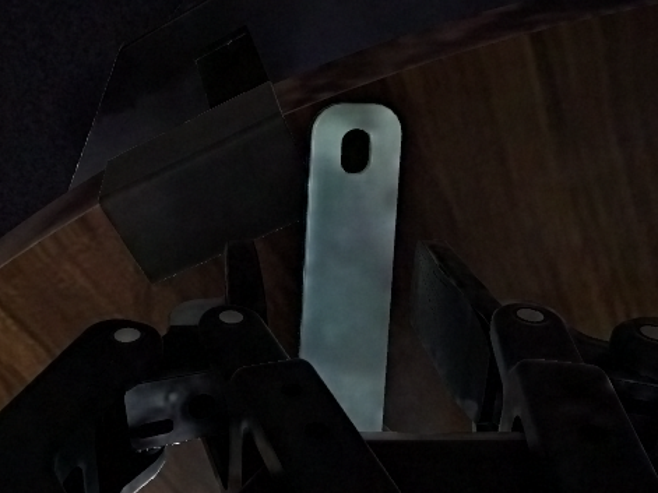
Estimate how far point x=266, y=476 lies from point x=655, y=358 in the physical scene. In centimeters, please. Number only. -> 7.0
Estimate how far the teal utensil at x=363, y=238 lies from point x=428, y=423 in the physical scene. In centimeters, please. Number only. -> 8.4
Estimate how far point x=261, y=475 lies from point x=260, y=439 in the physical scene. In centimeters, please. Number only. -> 0.5
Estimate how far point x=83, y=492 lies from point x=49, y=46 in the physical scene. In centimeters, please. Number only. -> 120.8
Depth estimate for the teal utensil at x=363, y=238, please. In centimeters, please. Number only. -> 17.2
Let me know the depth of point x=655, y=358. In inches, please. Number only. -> 4.9
